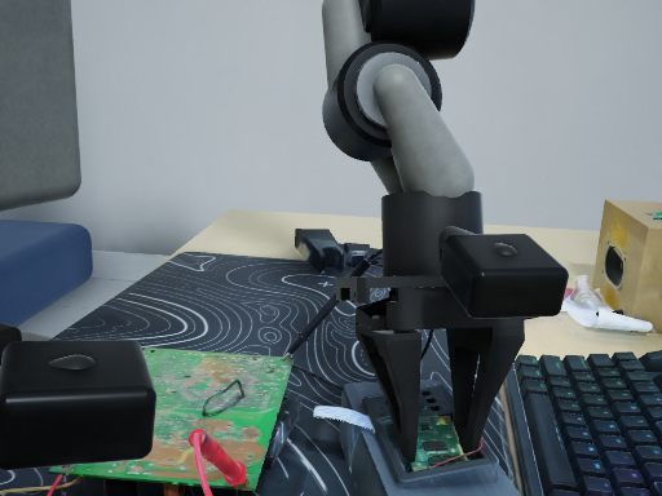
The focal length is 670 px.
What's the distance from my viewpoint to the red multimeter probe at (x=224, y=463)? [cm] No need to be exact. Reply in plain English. Looking through the camera, the red multimeter probe at (x=224, y=463) is about 30cm away.
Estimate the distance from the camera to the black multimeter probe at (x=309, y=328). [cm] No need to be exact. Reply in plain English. Measured from the camera, the black multimeter probe at (x=309, y=328) is 46cm away.
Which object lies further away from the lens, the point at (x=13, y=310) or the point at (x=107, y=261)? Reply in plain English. Looking at the point at (x=13, y=310) and the point at (x=107, y=261), the one further back is the point at (x=107, y=261).
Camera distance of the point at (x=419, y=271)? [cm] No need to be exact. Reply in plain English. The camera depth at the point at (x=419, y=271) is 35cm.
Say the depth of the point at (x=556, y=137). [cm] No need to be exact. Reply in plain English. The z-distance from the camera to the point at (x=556, y=137) is 164cm.
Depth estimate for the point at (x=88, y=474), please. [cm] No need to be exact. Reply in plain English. Relative to the camera, the point at (x=88, y=474) sits at a depth of 35cm.
